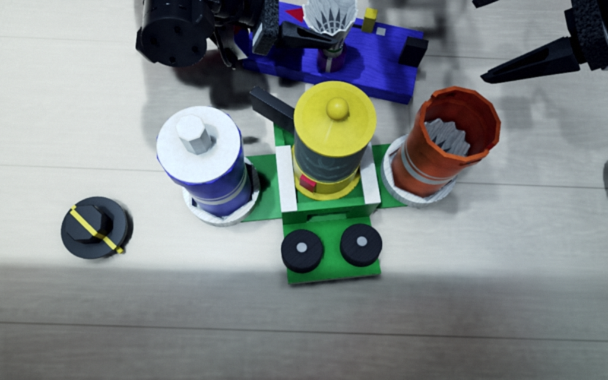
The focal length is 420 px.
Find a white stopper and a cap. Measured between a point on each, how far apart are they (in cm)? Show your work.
White stopper: at (198, 152), depth ≈ 38.6 cm
Cap: at (83, 236), depth ≈ 48.3 cm
Offset across the image ≈ 17.9 cm
Depth offset = 48.3 - 38.6 = 9.7 cm
Distance = √(offset across the image² + depth offset²) = √(17.9² + 9.7²) = 20.4 cm
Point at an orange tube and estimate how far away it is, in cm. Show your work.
Position in the image: (420, 164)
Edges: (415, 119), (468, 166)
Apparent size = √((468 - 415)² + (166 - 119)²) = 71 px
Actual size ≈ 7.1 cm
Distance = focal length × actual size / apparent size = 420 × 7.1 / 71 = 42.0 cm
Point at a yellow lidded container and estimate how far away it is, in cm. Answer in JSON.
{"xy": [319, 165], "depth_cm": 39.5}
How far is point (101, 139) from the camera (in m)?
0.567
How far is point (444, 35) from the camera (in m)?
0.632
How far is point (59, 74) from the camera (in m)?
0.593
